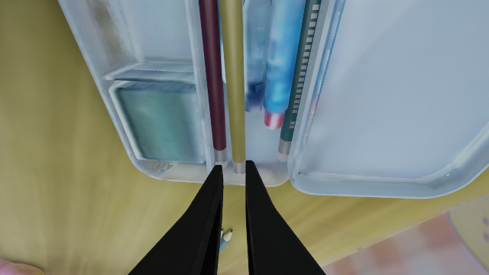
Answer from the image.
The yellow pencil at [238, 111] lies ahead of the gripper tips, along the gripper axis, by 0.012 metres.
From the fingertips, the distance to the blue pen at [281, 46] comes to 0.057 metres.
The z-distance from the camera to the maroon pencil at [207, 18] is 0.084 metres.
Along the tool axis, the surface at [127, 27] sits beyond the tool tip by 0.030 metres.
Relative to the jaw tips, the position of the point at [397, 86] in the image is higher.
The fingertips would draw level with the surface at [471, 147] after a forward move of 0.014 metres.
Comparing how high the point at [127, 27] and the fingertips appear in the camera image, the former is higher.
